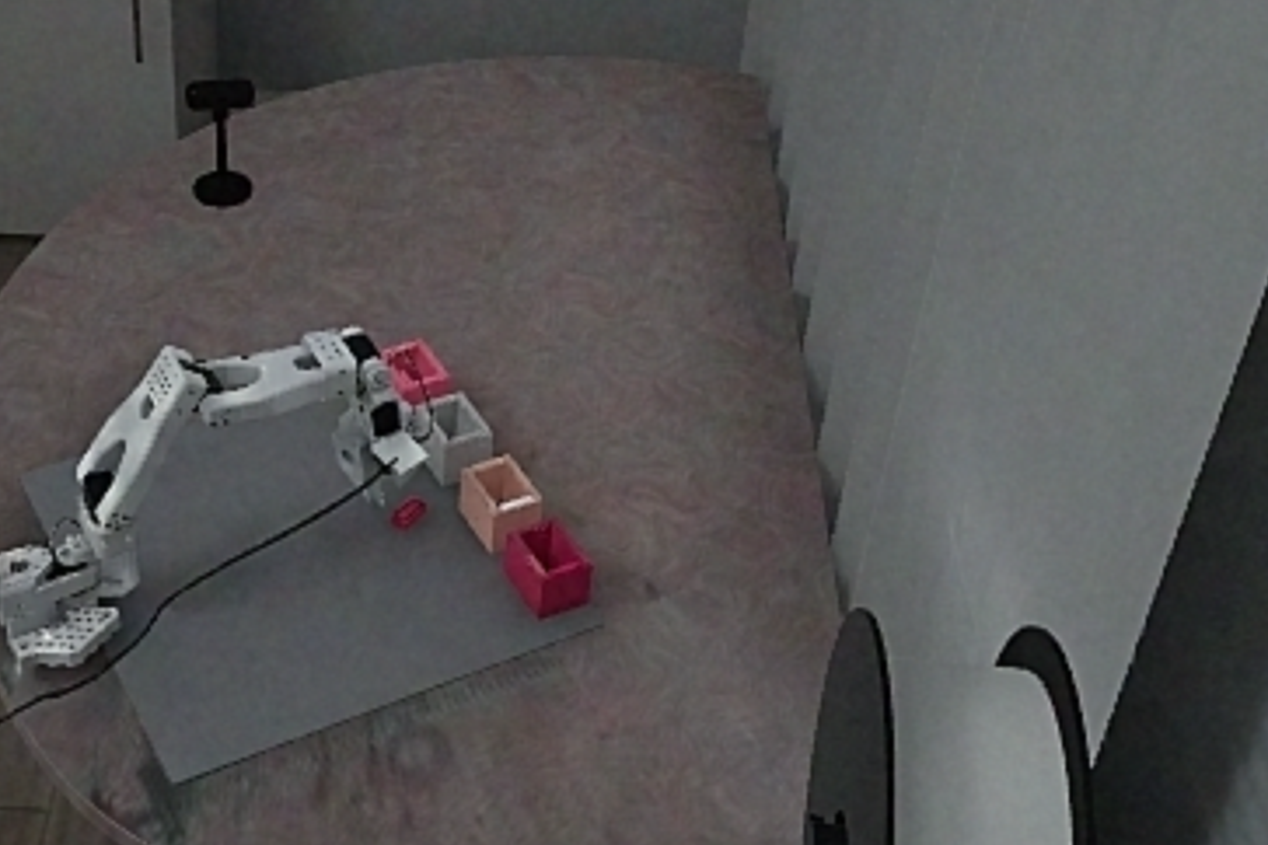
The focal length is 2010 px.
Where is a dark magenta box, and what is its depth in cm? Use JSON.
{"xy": [546, 542], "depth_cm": 172.6}
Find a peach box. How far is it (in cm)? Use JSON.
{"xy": [504, 480], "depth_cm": 178.6}
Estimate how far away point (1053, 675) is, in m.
0.70
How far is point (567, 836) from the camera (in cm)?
152.5
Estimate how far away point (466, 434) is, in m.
1.80
